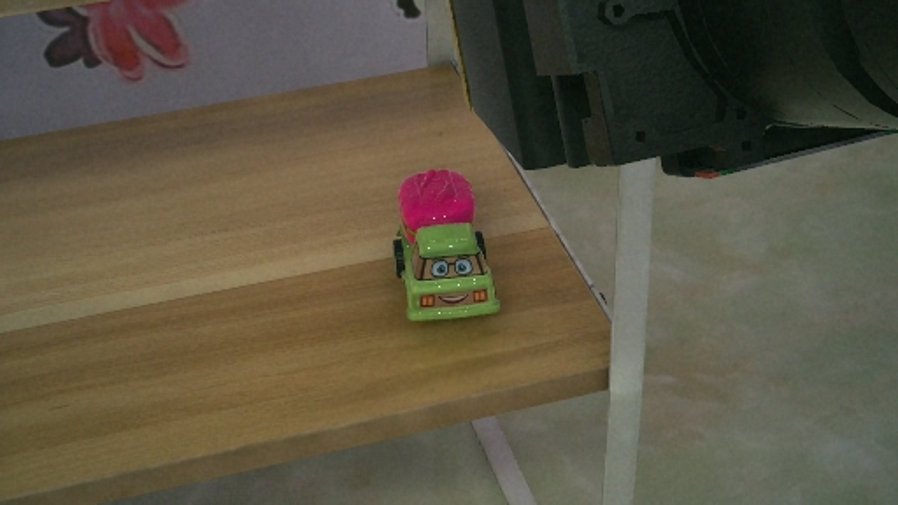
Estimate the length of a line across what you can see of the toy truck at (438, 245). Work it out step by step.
Actual size: about 3.2 cm
Opposite edges: (393, 256), (481, 236)
Size in pixels = sqrt((481 - 393)^2 + (256 - 236)^2) = 90 px
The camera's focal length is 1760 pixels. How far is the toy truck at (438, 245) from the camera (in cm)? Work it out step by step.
Distance from the camera = focal length * actual size / size in pixels = 1760 * 3.2 / 90 = 62.6 cm
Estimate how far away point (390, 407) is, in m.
0.559
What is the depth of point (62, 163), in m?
0.668
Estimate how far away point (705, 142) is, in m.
0.317
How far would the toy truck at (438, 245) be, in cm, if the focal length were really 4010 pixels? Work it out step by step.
Distance from the camera = focal length * actual size / size in pixels = 4010 * 3.2 / 90 = 142.6 cm
